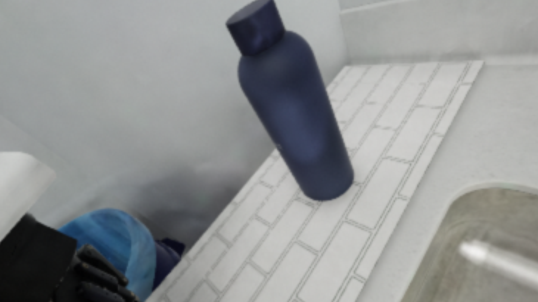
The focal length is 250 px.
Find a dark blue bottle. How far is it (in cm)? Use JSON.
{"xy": [285, 103], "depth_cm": 21.7}
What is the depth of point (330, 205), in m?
0.307
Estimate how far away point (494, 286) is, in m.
0.313
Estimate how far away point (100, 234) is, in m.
0.677
